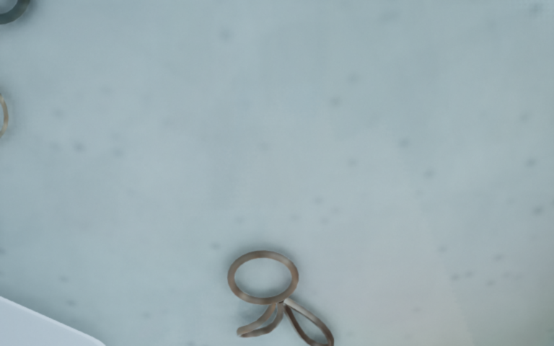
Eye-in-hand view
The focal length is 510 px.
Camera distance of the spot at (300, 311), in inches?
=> 5.8
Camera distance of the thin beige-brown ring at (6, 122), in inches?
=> 4.5
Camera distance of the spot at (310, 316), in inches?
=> 5.9
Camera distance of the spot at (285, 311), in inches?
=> 5.8
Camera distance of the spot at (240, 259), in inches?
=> 5.4
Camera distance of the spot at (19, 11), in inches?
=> 4.0
